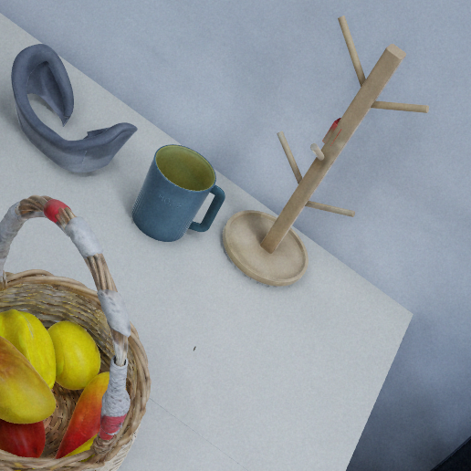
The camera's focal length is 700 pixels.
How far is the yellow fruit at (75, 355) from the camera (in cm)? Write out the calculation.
Actual size ≈ 6.8 cm
Opposite edges: (70, 321), (80, 388)
Apparent size = √((80 - 70)² + (388 - 321)²) = 68 px
Depth = focal length × actual size / apparent size = 700 × 6.8 / 68 = 70.0 cm
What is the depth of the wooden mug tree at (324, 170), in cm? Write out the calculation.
Actual size ≈ 33.8 cm
Opposite edges: (263, 283), (394, 44)
Apparent size = √((394 - 263)² + (283 - 44)²) = 273 px
Depth = focal length × actual size / apparent size = 700 × 33.8 / 273 = 86.7 cm
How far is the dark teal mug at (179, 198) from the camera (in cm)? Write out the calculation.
Actual size ≈ 12.0 cm
Opposite edges: (162, 241), (199, 153)
Apparent size = √((199 - 162)² + (241 - 153)²) = 95 px
Depth = focal length × actual size / apparent size = 700 × 12.0 / 95 = 88.4 cm
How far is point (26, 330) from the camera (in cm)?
64.5
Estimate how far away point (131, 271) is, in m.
0.846
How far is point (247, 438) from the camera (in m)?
0.772
